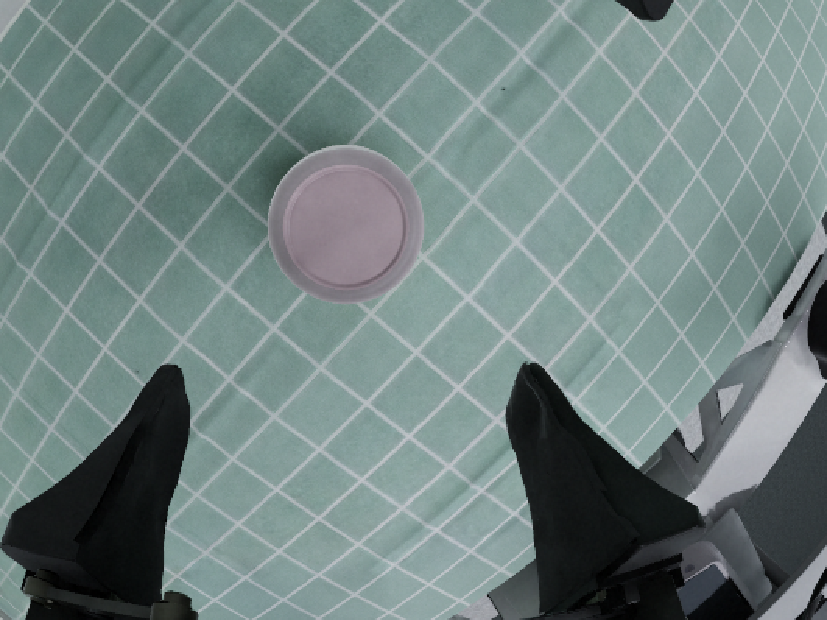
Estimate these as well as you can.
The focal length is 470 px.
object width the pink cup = 5.5 centimeters
